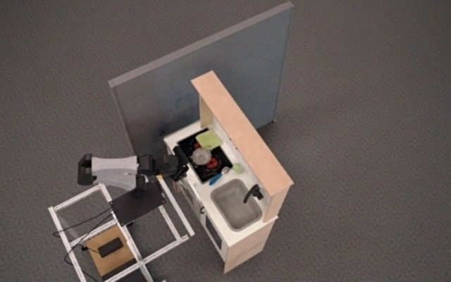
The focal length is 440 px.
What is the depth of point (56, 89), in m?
3.199
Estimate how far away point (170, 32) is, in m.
3.491
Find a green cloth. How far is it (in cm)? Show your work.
Position in the image: (201, 138)
Edges: (200, 145), (215, 136)
Apparent size = √((215 − 200)² + (145 − 136)²) = 17 px
Real size ≈ 9.2 cm
Distance = focal length × real size / apparent size = 440 × 9.2 / 17 = 238.1 cm
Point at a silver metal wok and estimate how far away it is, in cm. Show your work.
Position in the image: (200, 153)
Edges: (198, 148), (204, 164)
Apparent size = √((204 − 198)² + (164 − 148)²) = 17 px
Real size ≈ 8.6 cm
Distance = focal length × real size / apparent size = 440 × 8.6 / 17 = 222.6 cm
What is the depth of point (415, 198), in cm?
291.0
